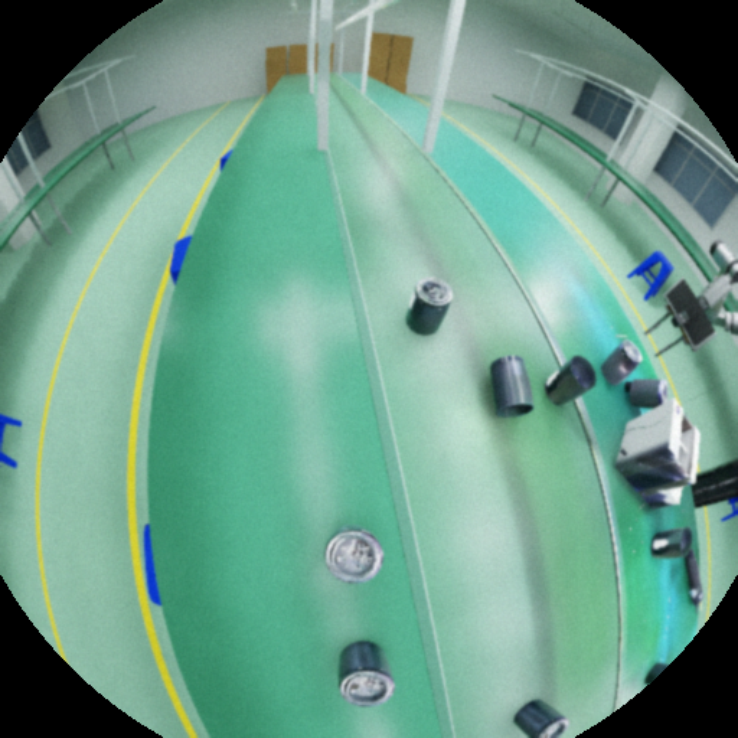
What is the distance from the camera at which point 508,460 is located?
1.452 feet

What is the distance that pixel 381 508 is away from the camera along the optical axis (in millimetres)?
390

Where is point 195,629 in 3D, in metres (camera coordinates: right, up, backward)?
(-0.268, -0.402, -0.261)

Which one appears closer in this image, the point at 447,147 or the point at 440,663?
the point at 440,663

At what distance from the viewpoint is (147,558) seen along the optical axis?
19.91 inches

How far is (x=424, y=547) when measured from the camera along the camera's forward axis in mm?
372

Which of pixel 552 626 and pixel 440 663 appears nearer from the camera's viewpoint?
pixel 440 663

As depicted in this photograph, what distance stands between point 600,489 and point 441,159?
126.3 centimetres

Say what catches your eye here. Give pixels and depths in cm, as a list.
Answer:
- white screw feeder box [659, 459]: 32.3 cm
- dark grey cylinder [506, 381]: 44.4 cm

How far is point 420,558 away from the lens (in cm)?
35.7

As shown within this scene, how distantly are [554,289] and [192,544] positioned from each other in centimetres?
95.7

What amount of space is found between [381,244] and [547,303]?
437mm

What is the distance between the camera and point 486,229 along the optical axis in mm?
732

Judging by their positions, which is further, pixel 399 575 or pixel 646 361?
pixel 646 361

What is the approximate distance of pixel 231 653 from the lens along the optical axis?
251mm

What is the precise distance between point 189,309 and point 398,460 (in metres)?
0.508

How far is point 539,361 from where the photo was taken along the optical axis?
54.3 centimetres

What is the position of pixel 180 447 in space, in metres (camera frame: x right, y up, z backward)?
(-0.310, -0.129, -0.398)
